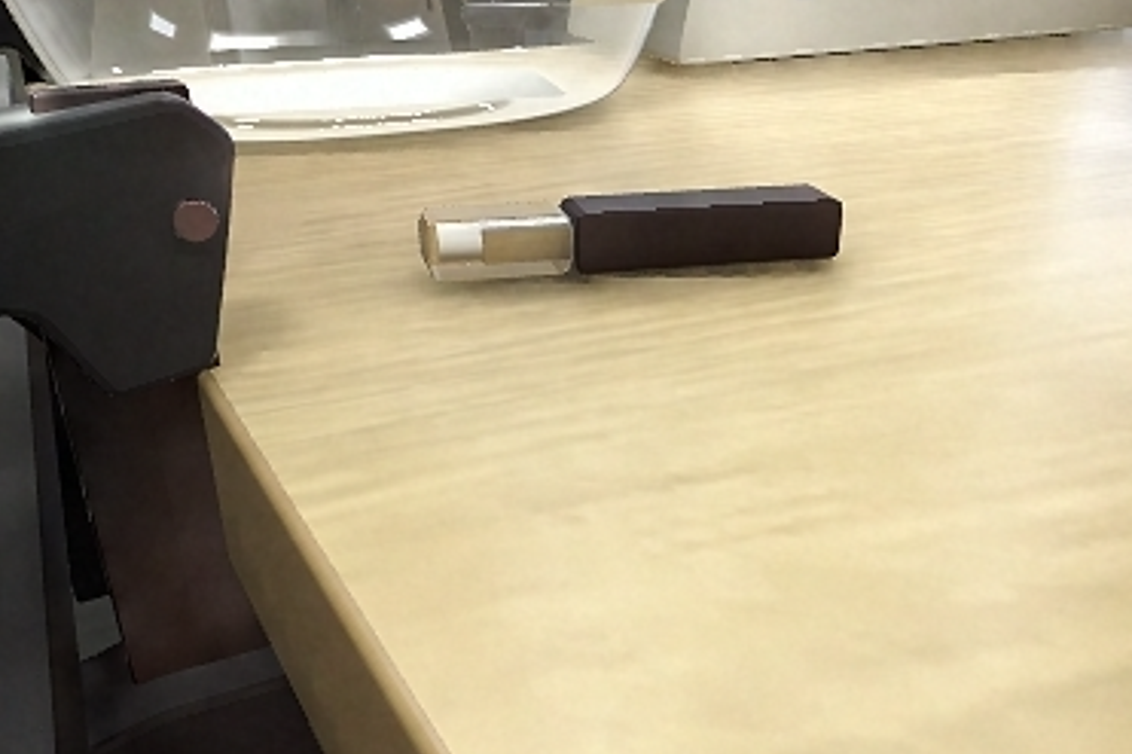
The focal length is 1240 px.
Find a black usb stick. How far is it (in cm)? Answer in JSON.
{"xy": [764, 224], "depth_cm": 18.2}
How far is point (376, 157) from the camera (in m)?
0.260
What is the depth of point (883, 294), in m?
0.175
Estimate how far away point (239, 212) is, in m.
0.219
